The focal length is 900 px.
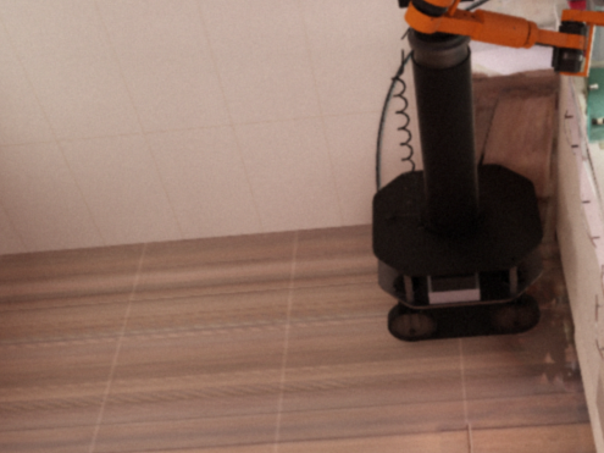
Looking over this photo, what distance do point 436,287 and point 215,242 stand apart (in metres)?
1.094

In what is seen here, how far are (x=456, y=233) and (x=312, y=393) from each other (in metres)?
0.689

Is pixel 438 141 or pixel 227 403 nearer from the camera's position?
pixel 438 141

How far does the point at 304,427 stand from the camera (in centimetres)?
275.3

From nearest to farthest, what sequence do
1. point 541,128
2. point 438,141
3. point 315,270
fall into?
1. point 438,141
2. point 541,128
3. point 315,270

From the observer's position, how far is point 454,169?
2.503 meters

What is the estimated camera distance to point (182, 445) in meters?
2.792

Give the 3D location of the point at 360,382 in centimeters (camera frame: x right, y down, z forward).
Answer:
(18.5, 49.6, 283.7)

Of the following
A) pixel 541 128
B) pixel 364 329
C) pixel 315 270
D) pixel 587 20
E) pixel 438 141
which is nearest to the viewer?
pixel 587 20

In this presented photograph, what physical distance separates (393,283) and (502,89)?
680 mm

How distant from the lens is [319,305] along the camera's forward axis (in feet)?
10.198

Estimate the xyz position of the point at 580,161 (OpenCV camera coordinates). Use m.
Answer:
(0.724, -0.169, 2.293)

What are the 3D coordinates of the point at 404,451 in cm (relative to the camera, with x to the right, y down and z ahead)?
(30.2, 66.3, 262.7)

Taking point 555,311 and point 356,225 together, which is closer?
point 555,311

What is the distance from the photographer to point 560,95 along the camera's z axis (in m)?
2.709

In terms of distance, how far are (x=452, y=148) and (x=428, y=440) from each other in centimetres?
87.1

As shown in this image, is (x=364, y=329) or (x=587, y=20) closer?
(x=587, y=20)

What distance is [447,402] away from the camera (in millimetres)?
2722

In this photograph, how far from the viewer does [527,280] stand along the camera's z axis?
8.766 feet

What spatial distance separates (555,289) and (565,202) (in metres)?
0.369

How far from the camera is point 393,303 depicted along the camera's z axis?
3055mm

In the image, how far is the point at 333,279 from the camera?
3.189 meters

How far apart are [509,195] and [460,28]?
98.9 centimetres
